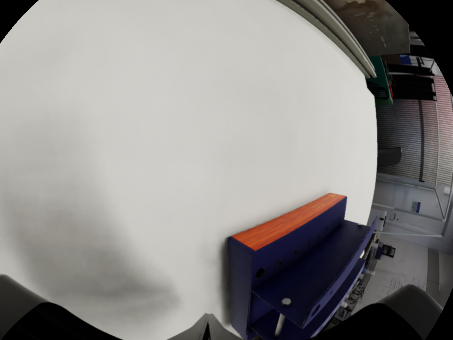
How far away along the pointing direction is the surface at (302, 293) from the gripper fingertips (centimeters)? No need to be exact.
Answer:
1 cm
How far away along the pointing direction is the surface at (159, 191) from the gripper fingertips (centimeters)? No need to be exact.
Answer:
3 cm
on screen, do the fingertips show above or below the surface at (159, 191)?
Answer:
below
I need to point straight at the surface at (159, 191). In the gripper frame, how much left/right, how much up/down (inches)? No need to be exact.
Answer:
left by 1 in / up by 3 in
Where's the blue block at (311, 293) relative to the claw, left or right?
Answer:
right
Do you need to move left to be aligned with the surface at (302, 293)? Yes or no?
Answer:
no
